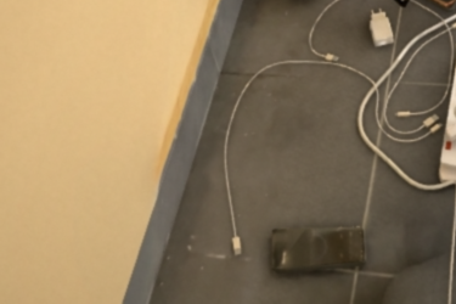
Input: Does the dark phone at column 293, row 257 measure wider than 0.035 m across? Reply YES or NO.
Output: YES.
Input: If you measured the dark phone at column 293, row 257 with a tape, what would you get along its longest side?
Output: 0.18 m.
